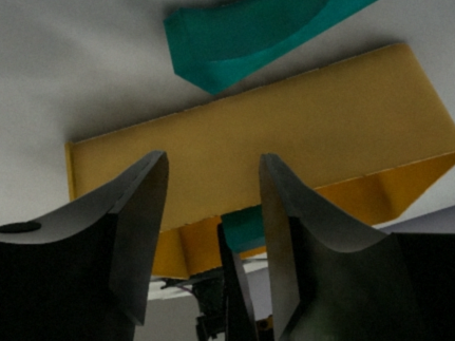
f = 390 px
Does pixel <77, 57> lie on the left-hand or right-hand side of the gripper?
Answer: Left.
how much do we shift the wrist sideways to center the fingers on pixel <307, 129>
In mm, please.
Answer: Right 43 millimeters.
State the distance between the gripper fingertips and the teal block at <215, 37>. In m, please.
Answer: About 0.04 meters.
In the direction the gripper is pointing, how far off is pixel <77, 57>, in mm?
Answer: About 34 millimeters.
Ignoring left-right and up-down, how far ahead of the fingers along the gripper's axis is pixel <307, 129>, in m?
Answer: About 0.03 meters.
